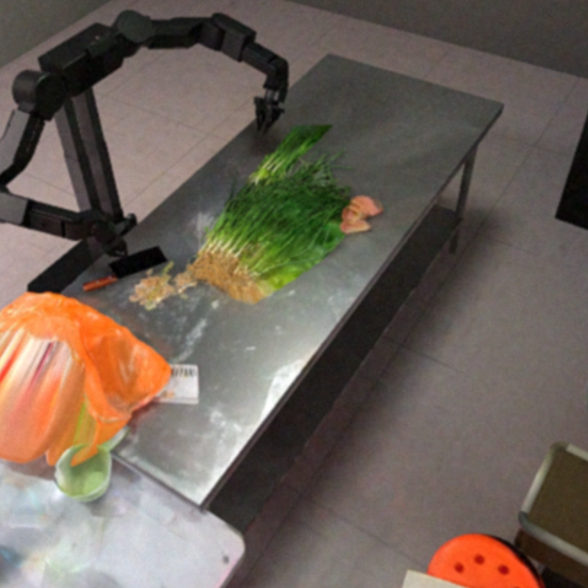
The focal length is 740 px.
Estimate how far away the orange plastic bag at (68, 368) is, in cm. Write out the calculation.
Physical size ≈ 46.4 cm
Endpoints: (16, 461), (100, 313)
Size in pixels = √((100 − 16)² + (461 − 313)²) = 170 px
Distance = focal length × physical size / size in pixels = 740 × 46.4 / 170 = 202.0 cm
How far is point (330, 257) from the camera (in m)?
2.380
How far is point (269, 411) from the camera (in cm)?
198.6
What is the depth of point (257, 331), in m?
2.181
